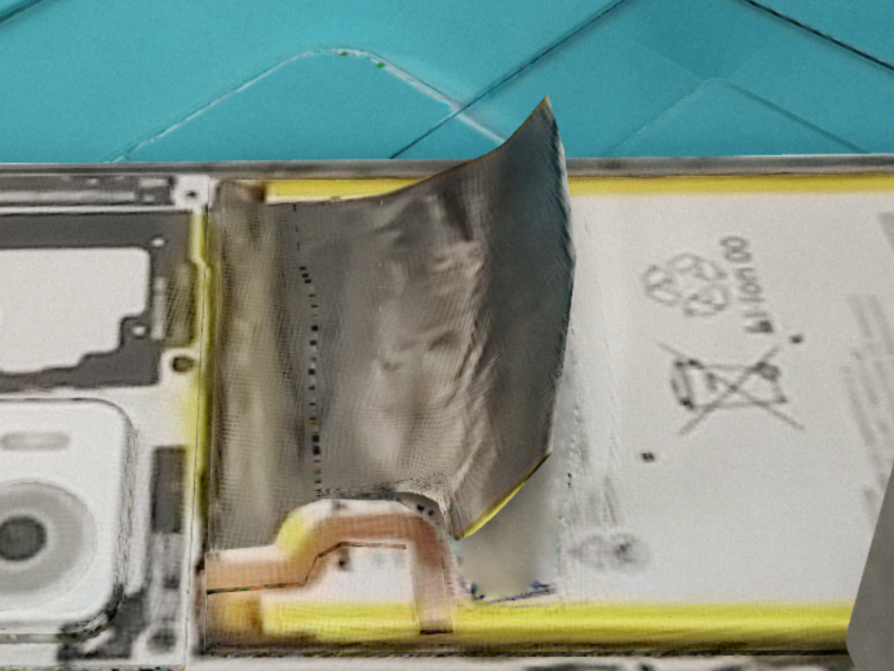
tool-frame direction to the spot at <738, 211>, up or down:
down
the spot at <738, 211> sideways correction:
5.4 centimetres to the right
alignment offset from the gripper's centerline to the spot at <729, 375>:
4.8 centimetres to the right, then 2.9 centimetres down
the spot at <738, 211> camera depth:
17.3 centimetres
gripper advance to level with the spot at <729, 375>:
6.1 centimetres
